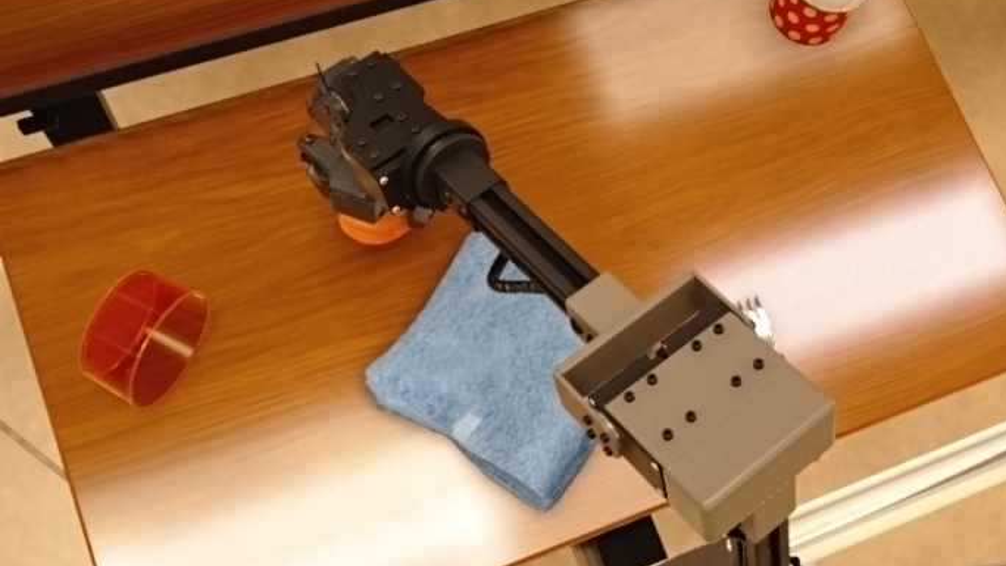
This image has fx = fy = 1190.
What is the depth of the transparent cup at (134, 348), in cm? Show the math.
True span ≈ 7.9 cm
Opposite edges: (109, 390), (175, 282)
Span in the image = √((175 - 109)² + (390 - 282)²) = 127 px
Distance = focal length · true span / span in the image = 1190 · 7.9 / 127 = 74.0 cm
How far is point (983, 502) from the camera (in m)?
1.541
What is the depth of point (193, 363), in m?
0.808
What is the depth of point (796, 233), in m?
0.901
